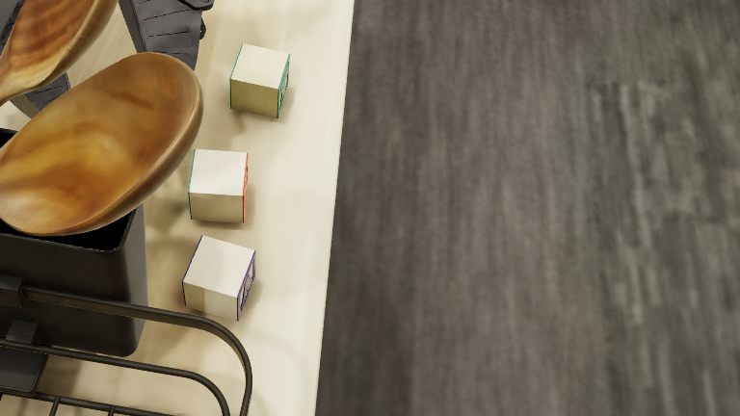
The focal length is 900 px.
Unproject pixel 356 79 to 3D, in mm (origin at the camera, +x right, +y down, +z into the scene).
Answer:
(-24, -241, 1689)

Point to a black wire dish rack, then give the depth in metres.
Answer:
[158, 313], 0.376 metres

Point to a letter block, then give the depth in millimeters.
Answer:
[217,202], 497 millimeters

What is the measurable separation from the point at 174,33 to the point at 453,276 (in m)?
1.06

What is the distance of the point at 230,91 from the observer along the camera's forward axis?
21.38 inches

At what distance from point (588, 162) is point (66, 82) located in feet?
4.32

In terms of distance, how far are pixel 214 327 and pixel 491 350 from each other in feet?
3.59

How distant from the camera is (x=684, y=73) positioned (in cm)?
179.2

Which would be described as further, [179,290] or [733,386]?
[733,386]

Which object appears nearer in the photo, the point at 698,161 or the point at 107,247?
the point at 107,247

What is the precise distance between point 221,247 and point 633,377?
110.5cm

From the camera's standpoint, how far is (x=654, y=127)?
5.607ft

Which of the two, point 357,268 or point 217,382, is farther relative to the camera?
point 357,268

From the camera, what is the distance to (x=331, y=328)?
141.4cm

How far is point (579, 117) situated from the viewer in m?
1.70

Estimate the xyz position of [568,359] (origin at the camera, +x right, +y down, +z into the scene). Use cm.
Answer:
(31.6, 24.1, 143.2)

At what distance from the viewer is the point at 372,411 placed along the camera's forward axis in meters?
1.35

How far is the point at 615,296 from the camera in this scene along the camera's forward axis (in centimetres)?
150.4

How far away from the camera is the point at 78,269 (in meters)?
0.36
